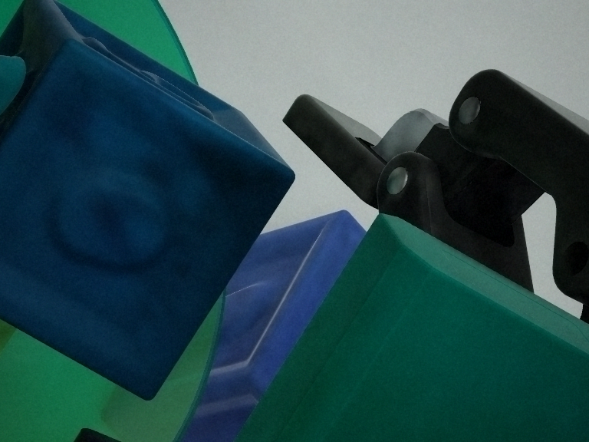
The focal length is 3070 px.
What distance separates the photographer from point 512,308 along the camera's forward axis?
387 millimetres

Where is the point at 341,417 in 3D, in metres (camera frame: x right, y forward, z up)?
(0.006, 0.385, -0.025)

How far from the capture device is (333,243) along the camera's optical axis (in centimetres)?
71.2

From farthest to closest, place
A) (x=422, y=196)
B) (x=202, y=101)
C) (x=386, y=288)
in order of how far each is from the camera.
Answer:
(x=202, y=101)
(x=422, y=196)
(x=386, y=288)

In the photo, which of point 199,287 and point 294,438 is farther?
point 199,287

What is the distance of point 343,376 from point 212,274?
21.5 centimetres

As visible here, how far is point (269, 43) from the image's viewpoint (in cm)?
78.8

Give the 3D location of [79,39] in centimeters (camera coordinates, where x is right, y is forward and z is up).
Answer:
(-4.1, 58.6, 3.5)

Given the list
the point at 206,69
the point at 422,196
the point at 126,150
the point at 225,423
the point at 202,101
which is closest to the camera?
the point at 422,196

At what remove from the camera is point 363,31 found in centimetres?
81.3

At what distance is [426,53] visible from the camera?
0.828 meters

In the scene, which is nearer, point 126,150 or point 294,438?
point 294,438

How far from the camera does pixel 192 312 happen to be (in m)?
0.600

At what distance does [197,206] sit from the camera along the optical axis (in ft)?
1.959

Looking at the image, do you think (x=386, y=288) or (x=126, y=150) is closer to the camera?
(x=386, y=288)

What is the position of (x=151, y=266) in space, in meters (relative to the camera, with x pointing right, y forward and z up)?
(-0.028, 0.598, -0.009)

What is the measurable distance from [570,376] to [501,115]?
0.438 ft

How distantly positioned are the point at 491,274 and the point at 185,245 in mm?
203

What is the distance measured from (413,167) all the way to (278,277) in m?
0.194

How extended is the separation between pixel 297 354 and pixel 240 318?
318 mm

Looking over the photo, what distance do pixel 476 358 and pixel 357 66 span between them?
1.400 feet

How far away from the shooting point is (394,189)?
53.1 cm

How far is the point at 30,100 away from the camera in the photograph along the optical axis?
58.2 centimetres
